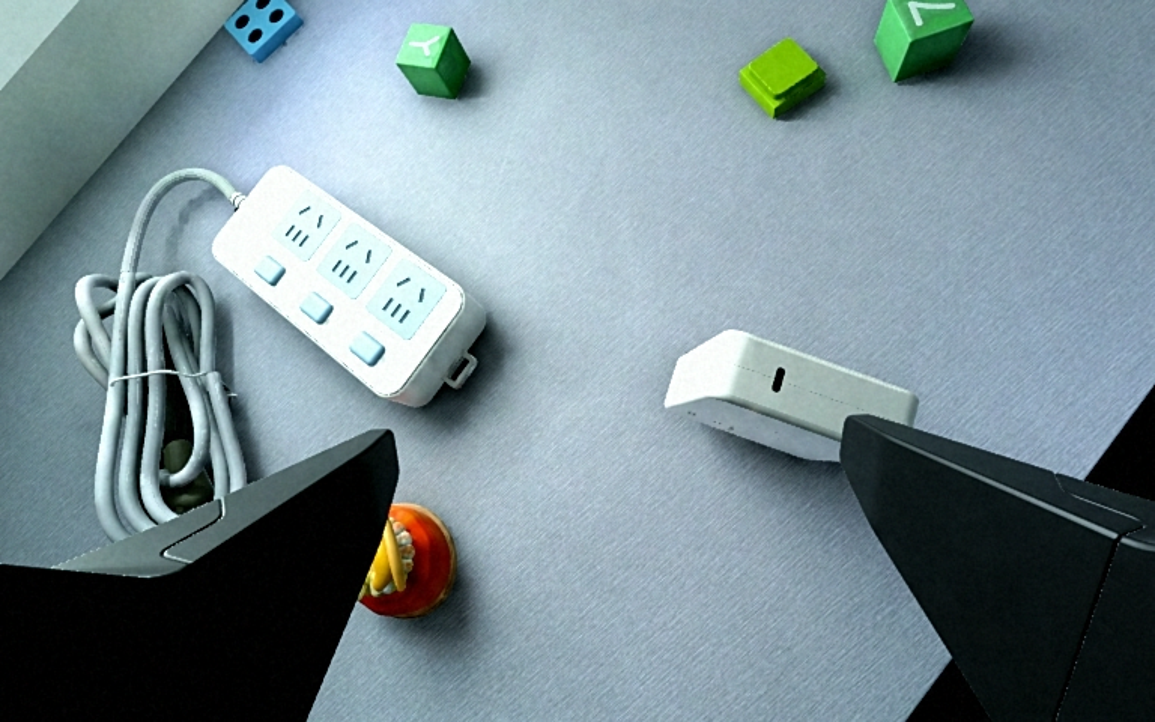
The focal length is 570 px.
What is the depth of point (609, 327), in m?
0.30
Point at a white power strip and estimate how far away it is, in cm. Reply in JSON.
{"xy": [403, 349], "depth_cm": 29.3}
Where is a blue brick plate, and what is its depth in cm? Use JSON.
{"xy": [275, 24], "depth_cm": 40.8}
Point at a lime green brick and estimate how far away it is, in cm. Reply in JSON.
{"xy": [790, 78], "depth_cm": 29.8}
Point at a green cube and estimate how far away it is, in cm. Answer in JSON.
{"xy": [904, 29], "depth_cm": 27.5}
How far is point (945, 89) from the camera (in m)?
0.29
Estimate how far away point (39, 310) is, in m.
0.41
